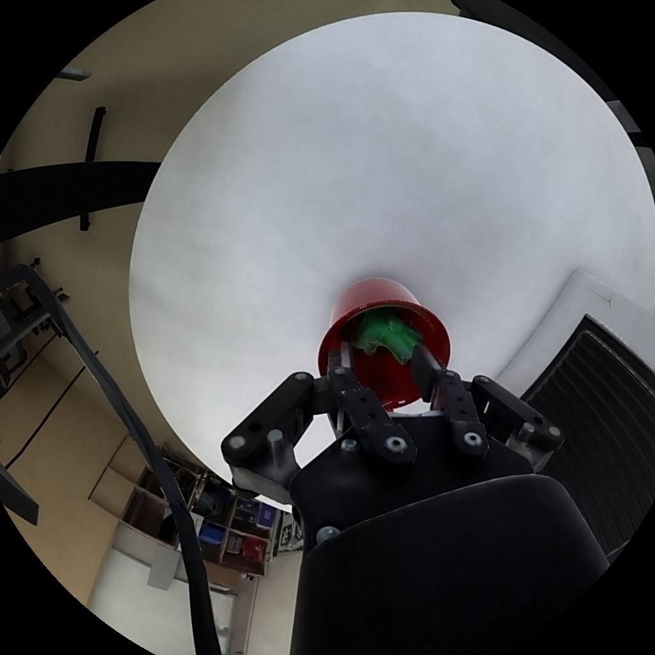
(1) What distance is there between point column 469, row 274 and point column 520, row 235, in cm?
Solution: 6.8
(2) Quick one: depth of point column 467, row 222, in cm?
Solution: 18.0
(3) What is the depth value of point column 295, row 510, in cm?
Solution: 6.6
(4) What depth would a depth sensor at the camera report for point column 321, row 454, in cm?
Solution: 7.3
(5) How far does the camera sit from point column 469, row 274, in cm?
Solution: 20.1
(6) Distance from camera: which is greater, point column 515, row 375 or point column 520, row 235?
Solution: point column 515, row 375
